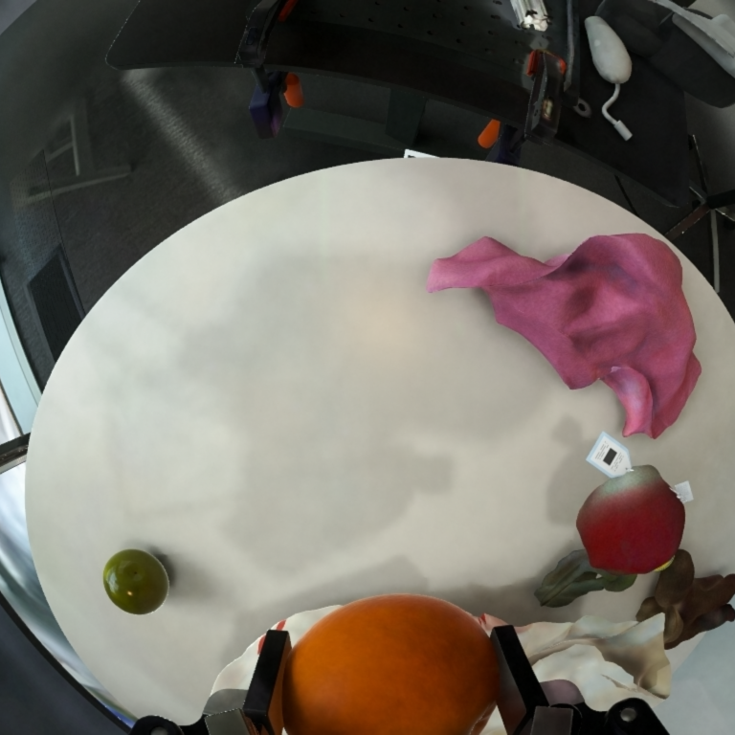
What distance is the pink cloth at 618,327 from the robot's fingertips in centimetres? 21.8
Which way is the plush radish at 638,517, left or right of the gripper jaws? right
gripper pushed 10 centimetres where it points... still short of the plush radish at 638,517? No
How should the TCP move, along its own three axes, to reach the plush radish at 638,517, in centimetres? 16.6 to the right, 1.4 down, 7.6 forward
